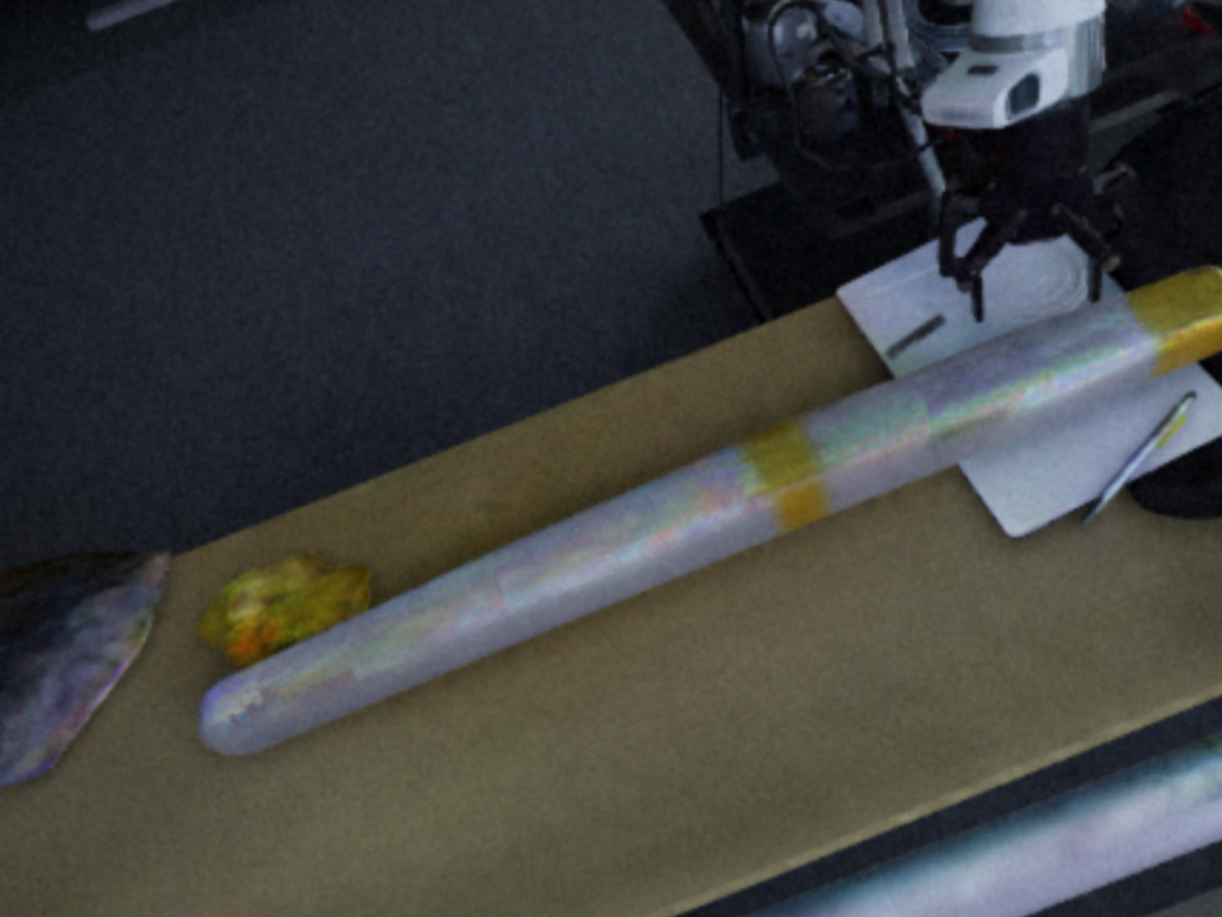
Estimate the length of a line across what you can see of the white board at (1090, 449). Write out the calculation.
True size ~ 20.3 cm
Opposite edges: (982, 504), (1220, 385)
Size in the image = sqrt((1220 - 982)**2 + (504 - 385)**2) = 266 px
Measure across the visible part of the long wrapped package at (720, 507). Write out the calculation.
True size ~ 7.5 cm
Opposite edges: (701, 460), (739, 551)
Size in the image = sqrt((739 - 701)**2 + (551 - 460)**2) = 99 px
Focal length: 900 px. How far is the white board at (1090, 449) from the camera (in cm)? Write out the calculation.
Depth = focal length * true size / size in the image = 900 * 20.3 / 266 = 68.7 cm
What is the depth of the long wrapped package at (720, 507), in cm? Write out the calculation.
Depth = focal length * true size / size in the image = 900 * 7.5 / 99 = 68.2 cm
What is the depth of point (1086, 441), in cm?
69.3
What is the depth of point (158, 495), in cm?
191.0
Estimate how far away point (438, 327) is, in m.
2.02
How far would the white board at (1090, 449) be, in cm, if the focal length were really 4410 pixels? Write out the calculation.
Depth = focal length * true size / size in the image = 4410 * 20.3 / 266 = 336.6 cm
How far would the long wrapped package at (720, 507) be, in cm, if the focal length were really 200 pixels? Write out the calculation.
Depth = focal length * true size / size in the image = 200 * 7.5 / 99 = 15.2 cm
